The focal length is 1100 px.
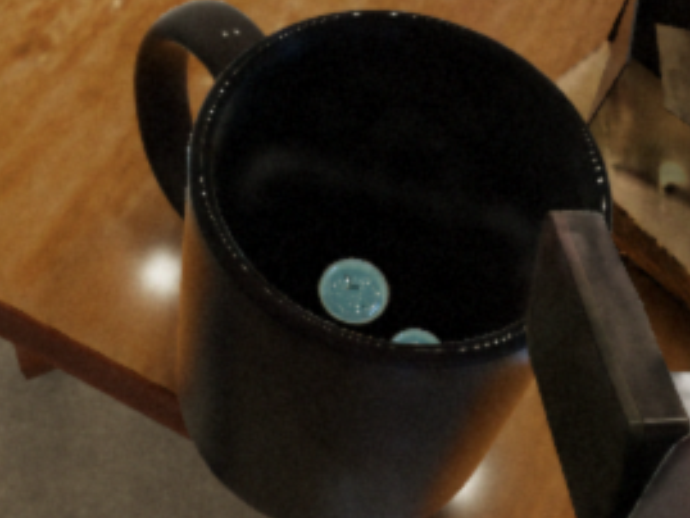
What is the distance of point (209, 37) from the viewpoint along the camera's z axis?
233 mm

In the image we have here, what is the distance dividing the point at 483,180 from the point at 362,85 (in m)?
0.04

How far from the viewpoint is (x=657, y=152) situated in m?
0.34

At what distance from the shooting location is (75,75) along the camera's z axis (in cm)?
32.8

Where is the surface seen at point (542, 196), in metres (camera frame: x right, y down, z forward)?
(0.041, -0.014, 0.237)

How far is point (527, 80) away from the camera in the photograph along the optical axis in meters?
0.23

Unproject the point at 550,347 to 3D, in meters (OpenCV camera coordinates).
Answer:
(0.024, 0.010, 0.136)

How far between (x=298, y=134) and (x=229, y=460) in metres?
0.08

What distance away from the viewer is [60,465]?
1073mm

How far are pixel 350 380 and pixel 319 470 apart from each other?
4.3 cm

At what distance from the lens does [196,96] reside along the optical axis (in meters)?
0.33

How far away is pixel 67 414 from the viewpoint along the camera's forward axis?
1100 millimetres

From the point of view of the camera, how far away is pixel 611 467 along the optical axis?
0.12 metres

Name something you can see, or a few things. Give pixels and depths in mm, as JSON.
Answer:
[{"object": "black mug", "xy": [432, 196], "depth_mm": 274}]
